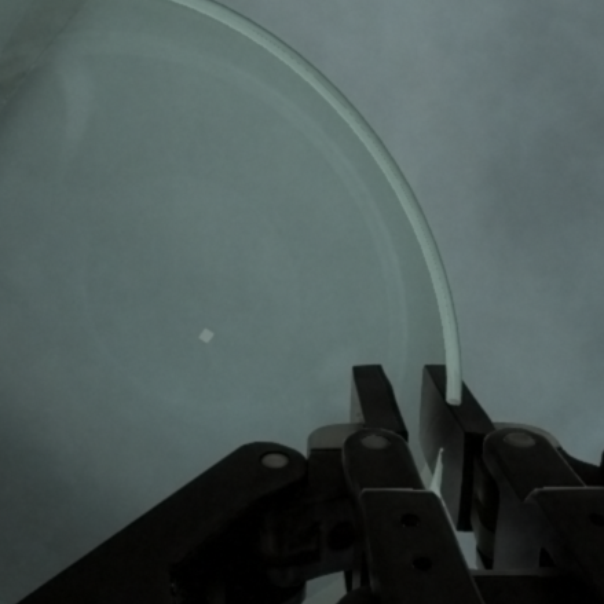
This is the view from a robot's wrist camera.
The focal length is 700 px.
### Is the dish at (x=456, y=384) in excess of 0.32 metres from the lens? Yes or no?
No

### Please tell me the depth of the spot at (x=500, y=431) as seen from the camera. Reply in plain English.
The range from the camera to the spot at (x=500, y=431) is 0.129 metres.

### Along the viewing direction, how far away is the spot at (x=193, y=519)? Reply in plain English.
The distance between the lens and the spot at (x=193, y=519) is 0.101 metres.

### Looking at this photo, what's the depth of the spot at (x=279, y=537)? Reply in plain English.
The spot at (x=279, y=537) is at a depth of 0.118 metres.

